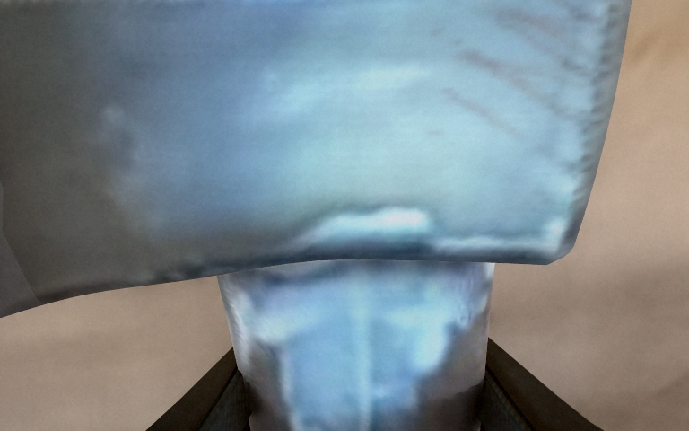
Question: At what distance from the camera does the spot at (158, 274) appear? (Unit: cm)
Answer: About 6.4cm from the camera.

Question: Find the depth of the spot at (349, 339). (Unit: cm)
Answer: The spot at (349, 339) sits about 6.6cm away.

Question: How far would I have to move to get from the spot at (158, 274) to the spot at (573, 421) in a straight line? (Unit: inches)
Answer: My estimate is 2.3in.

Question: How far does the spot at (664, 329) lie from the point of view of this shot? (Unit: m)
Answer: It's about 0.137m away.

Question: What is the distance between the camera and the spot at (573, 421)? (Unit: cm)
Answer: Approximately 6.1cm.

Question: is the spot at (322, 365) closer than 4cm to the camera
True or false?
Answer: false

